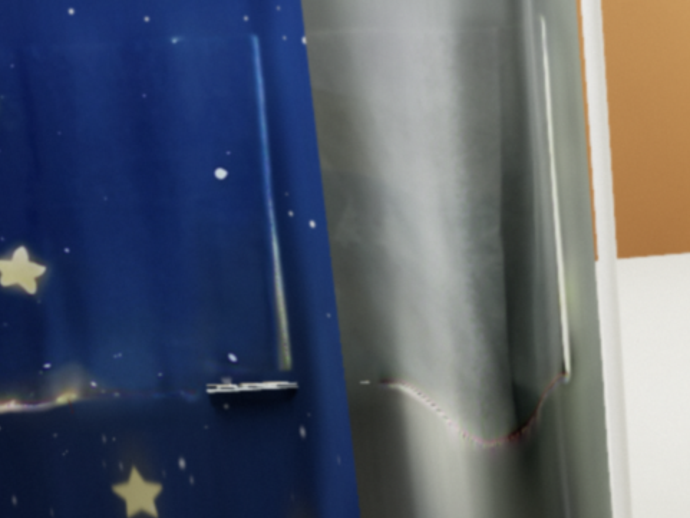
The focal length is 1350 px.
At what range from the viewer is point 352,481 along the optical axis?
194.9 cm

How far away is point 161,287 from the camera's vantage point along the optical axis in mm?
1972

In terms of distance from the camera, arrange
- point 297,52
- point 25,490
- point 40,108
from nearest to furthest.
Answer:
point 297,52 → point 40,108 → point 25,490

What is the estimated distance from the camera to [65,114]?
193.4cm

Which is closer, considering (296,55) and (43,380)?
(296,55)

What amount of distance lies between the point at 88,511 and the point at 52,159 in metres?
0.546

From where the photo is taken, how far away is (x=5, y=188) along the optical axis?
1966mm

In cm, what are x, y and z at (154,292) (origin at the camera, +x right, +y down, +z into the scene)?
(-27.8, 4.8, 197.5)

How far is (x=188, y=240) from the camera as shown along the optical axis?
76.82 inches

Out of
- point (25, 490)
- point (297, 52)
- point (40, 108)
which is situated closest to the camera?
point (297, 52)

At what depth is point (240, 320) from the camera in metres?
1.967

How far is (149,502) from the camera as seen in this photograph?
205.9cm

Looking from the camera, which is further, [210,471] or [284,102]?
[210,471]

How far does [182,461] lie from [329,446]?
23.3cm

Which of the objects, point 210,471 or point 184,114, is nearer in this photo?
point 184,114

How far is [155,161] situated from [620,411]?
73.5 cm

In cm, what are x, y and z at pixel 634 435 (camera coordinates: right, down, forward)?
(77.3, 47.1, 358.1)

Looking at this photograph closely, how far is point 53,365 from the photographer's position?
203.0 centimetres

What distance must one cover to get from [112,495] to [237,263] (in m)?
0.427

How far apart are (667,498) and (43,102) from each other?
6.233ft

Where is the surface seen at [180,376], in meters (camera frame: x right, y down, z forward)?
(-0.244, 0.174, 2.003)

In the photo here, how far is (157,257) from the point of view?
6.436 ft

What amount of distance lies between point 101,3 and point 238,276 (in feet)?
1.405
